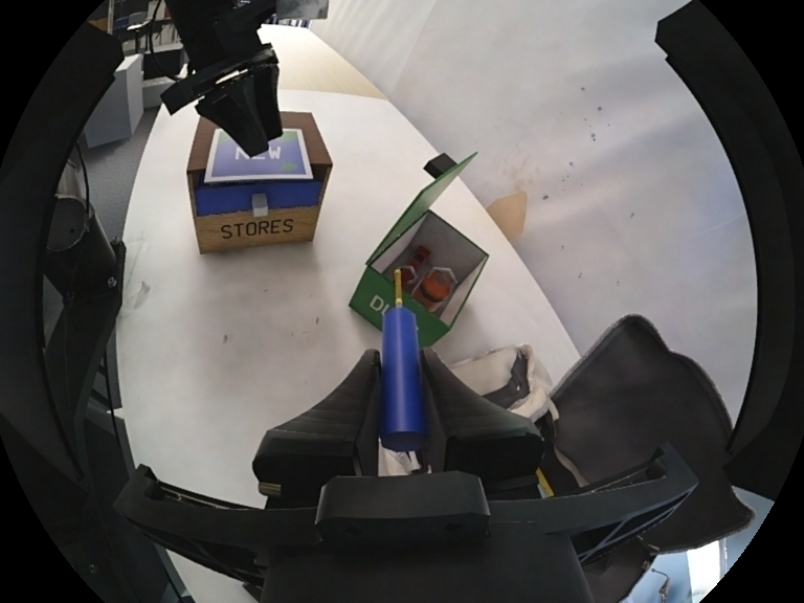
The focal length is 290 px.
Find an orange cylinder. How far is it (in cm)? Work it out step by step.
Pixel: (427, 292)
Edges: (423, 277), (447, 296)
Size in pixels = sqrt((447 - 423)^2 + (296 - 277)^2) = 31 px
Actual size ≈ 4.3 cm
Distance = focal length * actual size / size in pixels = 290 * 4.3 / 31 = 40.2 cm
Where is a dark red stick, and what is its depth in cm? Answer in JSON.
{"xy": [422, 251], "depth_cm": 46.3}
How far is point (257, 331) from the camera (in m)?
0.317
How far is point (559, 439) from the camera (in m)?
0.288
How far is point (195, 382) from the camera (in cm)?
25.6
